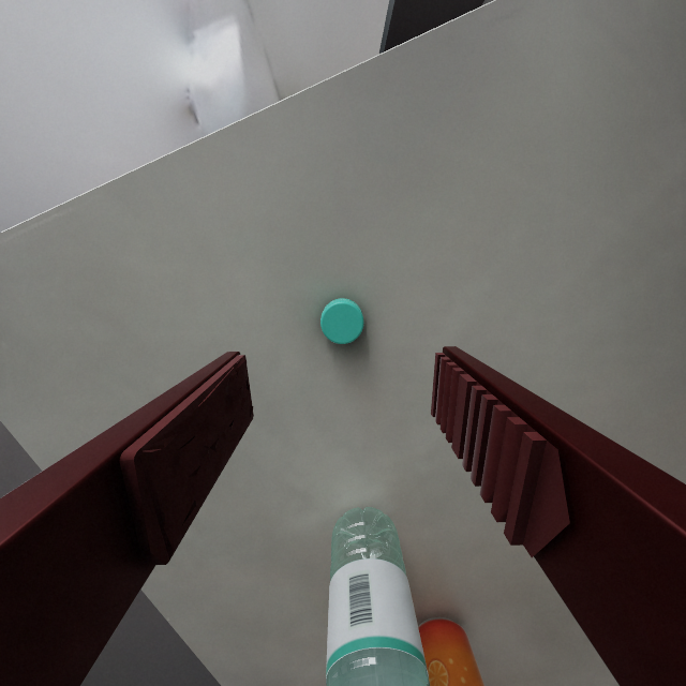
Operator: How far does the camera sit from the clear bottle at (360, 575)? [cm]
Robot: 19.4
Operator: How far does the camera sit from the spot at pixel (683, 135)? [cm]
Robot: 17.4
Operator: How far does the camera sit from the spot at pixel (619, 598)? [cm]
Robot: 2.9
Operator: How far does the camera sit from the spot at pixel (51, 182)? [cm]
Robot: 86.4
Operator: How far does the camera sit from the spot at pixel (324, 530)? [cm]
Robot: 26.4
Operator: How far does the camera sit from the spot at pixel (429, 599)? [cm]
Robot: 29.2
